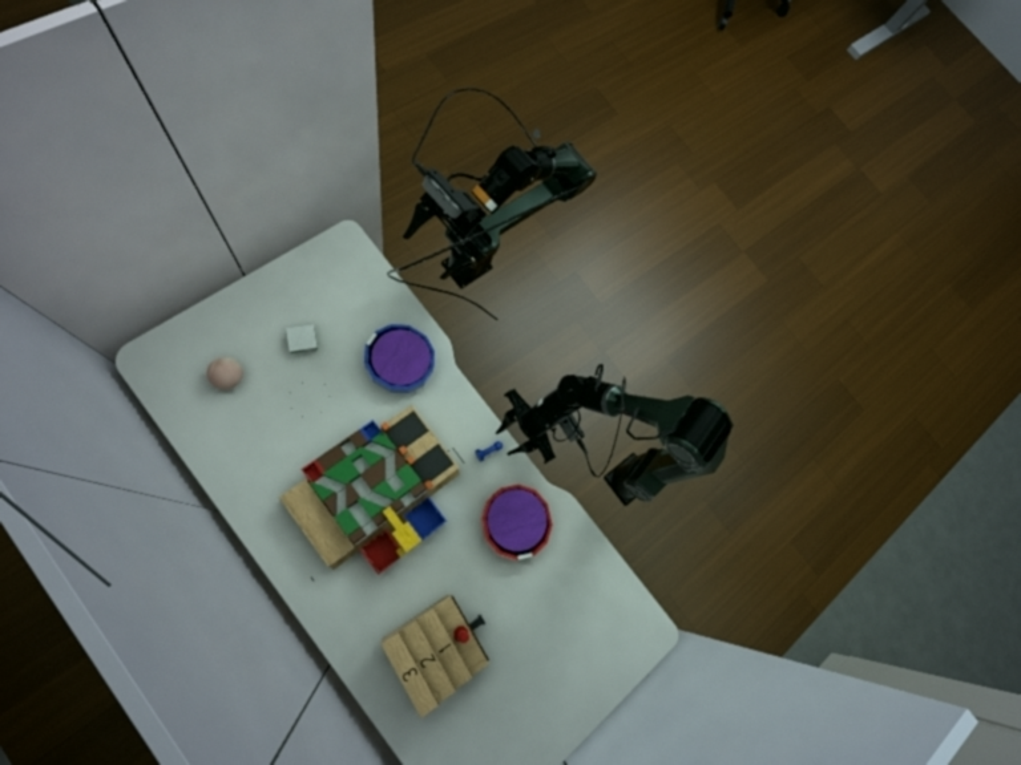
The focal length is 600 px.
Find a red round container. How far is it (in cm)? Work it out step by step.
Position in the image: (487, 505)
Edge pixels: (508, 486), (524, 557)
Size in pixels = √((524 - 508)² + (557 - 486)²) = 73 px
Physical size ≈ 15.1 cm
Distance = focal length · physical size / size in pixels = 600 · 15.1 / 73 = 124.1 cm
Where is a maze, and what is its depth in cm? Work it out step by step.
Position in the image: (379, 541)
Edge pixels: (311, 541), (444, 447)
Size in pixels = √((444 - 311)² + (541 - 447)²) = 163 px
Physical size ≈ 31.8 cm
Distance = focal length · physical size / size in pixels = 600 · 31.8 / 163 = 117.1 cm
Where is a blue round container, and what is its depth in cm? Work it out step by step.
Position in the image: (407, 388)
Edge pixels: (364, 358), (434, 358)
Size in pixels = 434 - 364 = 70 px
Physical size ≈ 15.1 cm
Distance = focal length · physical size / size in pixels = 600 · 15.1 / 70 = 129.4 cm
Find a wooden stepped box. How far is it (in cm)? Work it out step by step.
Position in the image: (423, 655)
Edge pixels: (416, 615), (462, 684)
Size in pixels = √((462 - 416)² + (684 - 615)²) = 83 px
Physical size ≈ 15.3 cm
Distance = focal length · physical size / size in pixels = 600 · 15.3 / 83 = 110.6 cm
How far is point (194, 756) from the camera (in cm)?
54.1
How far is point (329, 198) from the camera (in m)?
1.345
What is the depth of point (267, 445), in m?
1.238
